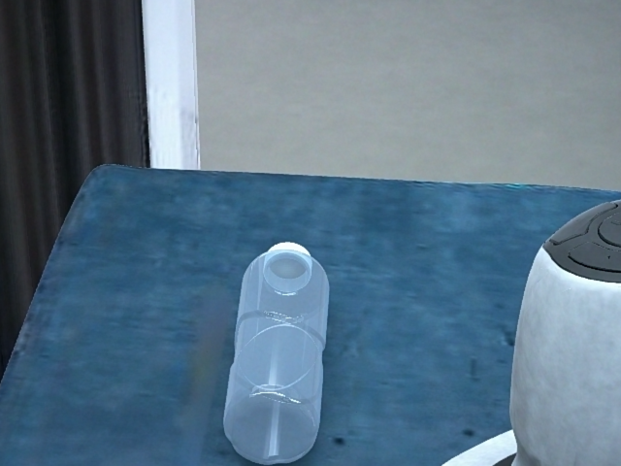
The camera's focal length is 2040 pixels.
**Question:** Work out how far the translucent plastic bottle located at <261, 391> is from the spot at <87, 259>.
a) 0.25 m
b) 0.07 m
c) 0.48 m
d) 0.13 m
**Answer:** a) 0.25 m

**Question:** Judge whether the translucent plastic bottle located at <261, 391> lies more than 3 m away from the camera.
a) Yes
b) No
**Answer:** b) No

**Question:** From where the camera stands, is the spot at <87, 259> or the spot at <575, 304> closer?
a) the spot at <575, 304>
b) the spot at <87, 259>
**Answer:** a) the spot at <575, 304>

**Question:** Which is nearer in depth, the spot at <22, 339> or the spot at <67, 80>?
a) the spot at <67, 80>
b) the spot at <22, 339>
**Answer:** b) the spot at <22, 339>

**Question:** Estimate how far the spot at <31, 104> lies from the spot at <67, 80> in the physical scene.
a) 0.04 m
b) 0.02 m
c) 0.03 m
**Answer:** a) 0.04 m

